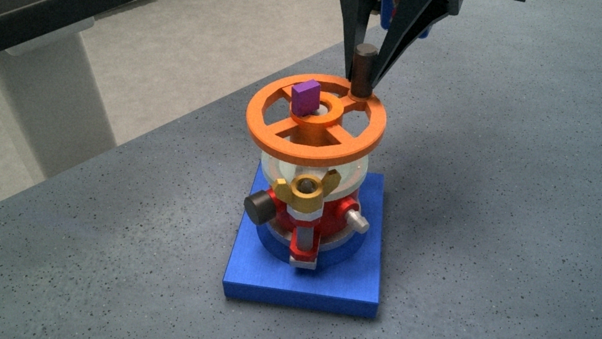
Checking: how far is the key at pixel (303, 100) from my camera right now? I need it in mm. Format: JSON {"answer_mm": 309}
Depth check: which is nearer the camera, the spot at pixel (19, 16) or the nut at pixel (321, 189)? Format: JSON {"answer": "nut at pixel (321, 189)"}
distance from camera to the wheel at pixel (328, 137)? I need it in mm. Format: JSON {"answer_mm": 317}
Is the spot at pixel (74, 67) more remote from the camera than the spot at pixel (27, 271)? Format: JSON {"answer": true}
